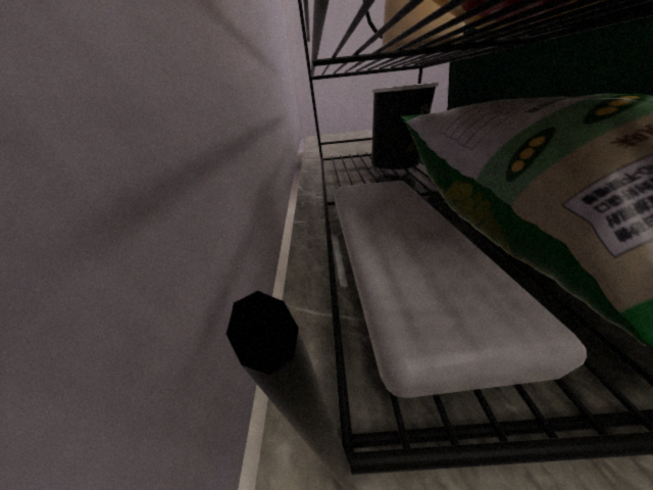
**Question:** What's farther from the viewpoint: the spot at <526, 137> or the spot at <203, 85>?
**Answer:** the spot at <526, 137>

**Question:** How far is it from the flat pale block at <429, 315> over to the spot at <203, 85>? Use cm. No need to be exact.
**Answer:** 15 centimeters

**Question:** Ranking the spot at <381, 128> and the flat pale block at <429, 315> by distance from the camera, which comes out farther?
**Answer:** the spot at <381, 128>

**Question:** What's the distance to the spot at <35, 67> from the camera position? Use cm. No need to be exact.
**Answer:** 4 centimeters

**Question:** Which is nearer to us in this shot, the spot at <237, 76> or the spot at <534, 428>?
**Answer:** the spot at <534, 428>

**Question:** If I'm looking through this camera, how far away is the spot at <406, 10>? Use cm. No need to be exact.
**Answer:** 8 centimeters

